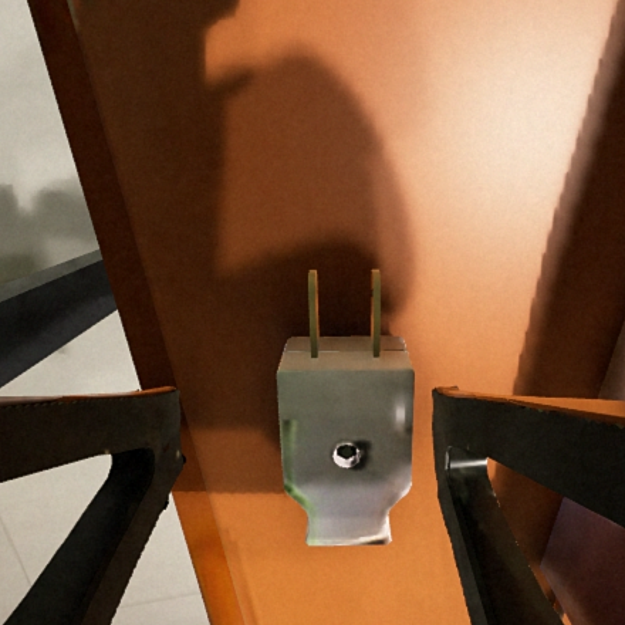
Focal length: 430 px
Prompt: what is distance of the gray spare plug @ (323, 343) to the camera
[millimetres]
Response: 95 mm

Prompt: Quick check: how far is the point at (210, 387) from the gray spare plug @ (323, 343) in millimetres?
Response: 31 mm

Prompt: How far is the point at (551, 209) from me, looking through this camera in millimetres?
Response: 85 mm

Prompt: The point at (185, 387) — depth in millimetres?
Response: 107 mm

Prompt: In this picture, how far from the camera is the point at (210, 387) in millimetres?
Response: 106 mm

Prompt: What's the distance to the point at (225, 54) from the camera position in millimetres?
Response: 80 mm

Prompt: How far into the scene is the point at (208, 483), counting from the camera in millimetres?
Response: 116 mm

